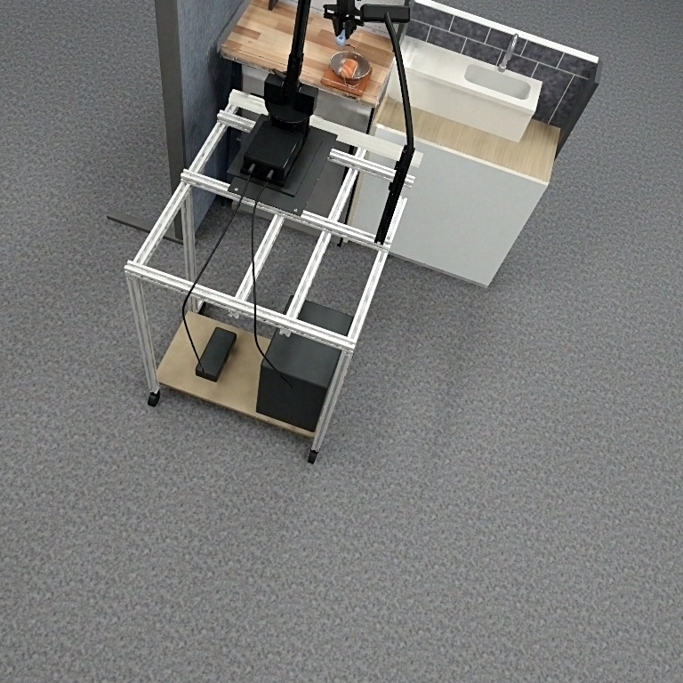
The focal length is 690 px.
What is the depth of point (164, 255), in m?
2.056
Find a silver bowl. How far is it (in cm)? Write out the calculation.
Pixel: (337, 58)
Endpoints: (336, 53), (362, 77)
Size in the image = sqrt((362 - 336)**2 + (77 - 53)**2) = 35 px
True size ~ 8.4 cm
Depth = focal length * true size / size in the image = 690 * 8.4 / 35 = 165.6 cm
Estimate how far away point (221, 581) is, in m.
1.631
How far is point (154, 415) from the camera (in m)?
1.806
